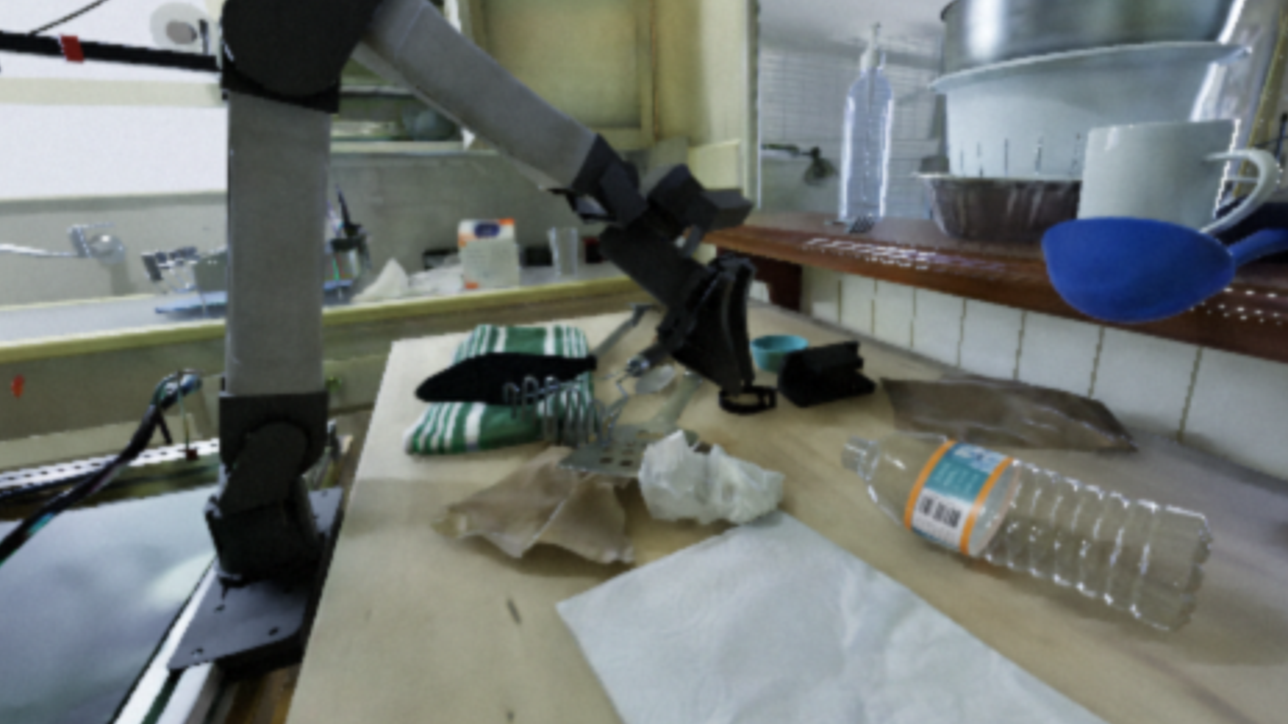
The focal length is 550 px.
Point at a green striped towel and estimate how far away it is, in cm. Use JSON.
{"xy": [478, 431], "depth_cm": 49.9}
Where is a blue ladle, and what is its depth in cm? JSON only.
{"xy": [1117, 251], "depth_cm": 28.4}
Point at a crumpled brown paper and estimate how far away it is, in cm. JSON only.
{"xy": [523, 520], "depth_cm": 38.3}
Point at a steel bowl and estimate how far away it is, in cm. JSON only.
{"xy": [1050, 1], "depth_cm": 47.9}
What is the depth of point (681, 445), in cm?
40.5
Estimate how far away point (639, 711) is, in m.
0.248
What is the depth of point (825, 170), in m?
2.046
